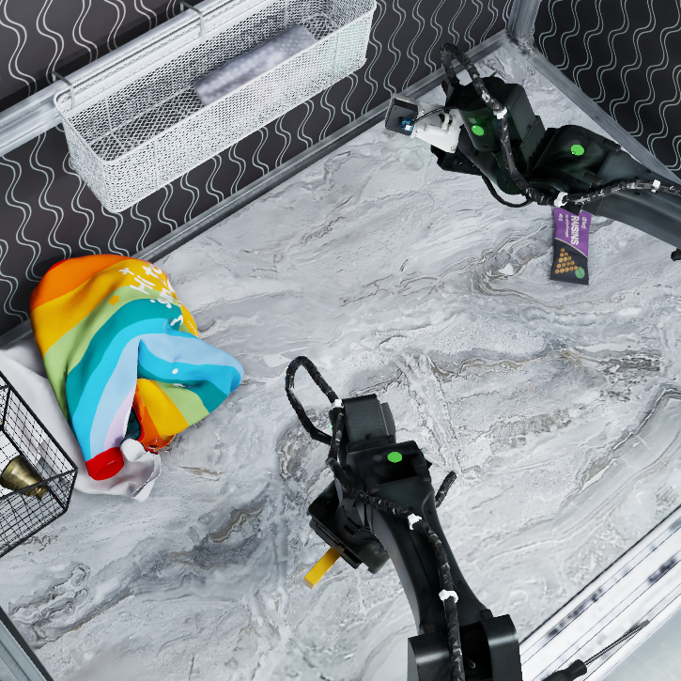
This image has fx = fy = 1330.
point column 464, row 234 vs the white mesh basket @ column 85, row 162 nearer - the white mesh basket @ column 85, row 162
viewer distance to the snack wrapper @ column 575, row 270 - 1.8 meters
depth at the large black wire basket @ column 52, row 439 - 1.3 meters
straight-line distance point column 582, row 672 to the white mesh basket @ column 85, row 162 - 0.8 meters
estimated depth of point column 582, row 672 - 1.6 meters
